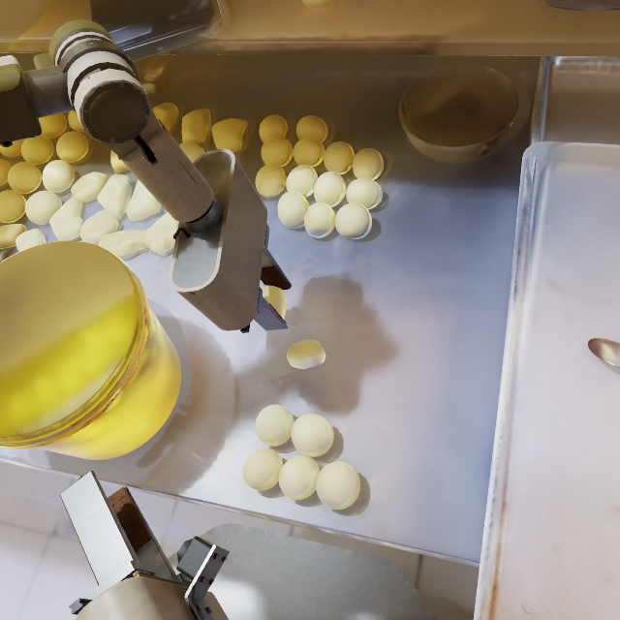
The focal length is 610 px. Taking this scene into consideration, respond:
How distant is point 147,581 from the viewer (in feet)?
1.173

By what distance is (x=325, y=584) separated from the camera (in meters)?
1.037

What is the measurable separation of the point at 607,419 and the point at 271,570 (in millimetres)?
735

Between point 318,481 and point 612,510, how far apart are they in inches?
10.45

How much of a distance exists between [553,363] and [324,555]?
0.671 metres

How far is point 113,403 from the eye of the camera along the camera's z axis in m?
0.584

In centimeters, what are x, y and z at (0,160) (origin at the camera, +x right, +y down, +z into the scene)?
(-46.6, -22.5, 92.0)

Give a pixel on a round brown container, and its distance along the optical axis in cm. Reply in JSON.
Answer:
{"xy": [434, 113], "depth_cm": 81.4}

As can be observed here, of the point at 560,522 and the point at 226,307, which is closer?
the point at 560,522

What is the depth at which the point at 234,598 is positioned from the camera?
1.054 m

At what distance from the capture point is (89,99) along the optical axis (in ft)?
1.354

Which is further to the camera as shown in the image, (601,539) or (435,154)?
(435,154)

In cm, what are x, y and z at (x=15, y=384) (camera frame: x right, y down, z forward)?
(-27.7, 6.9, 57.3)

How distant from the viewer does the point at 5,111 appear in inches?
16.52

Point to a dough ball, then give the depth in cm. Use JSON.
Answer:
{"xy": [258, 478], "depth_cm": 61.7}

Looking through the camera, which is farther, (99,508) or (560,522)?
(560,522)

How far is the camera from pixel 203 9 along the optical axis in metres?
0.630

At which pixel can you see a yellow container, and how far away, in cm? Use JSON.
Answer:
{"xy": [92, 298], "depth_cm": 60.2}

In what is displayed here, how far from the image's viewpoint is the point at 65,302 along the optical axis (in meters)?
0.606

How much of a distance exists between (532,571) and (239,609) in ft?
2.369
